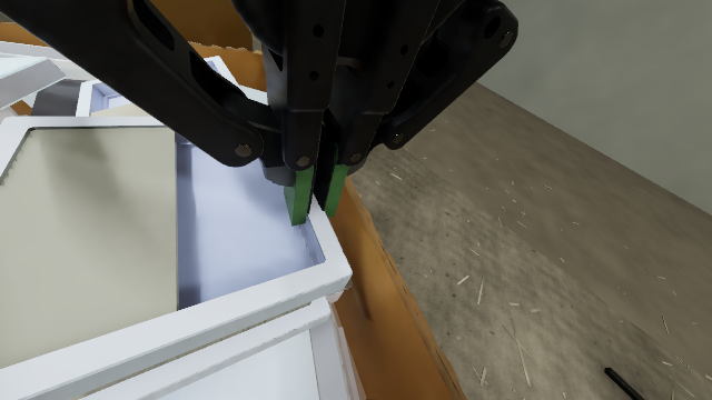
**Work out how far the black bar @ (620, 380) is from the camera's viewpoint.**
Roughly 84.4 cm.

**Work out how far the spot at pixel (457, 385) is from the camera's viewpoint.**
Roughly 13.5 cm.

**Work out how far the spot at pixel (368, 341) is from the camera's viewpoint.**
Roughly 21.8 cm.

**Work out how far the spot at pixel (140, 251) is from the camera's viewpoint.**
Roughly 8.0 cm.

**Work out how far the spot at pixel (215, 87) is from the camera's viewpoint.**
Roughly 6.9 cm.

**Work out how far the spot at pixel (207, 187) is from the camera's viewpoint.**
Roughly 11.9 cm.

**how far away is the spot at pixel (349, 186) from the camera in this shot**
Roughly 21.3 cm.

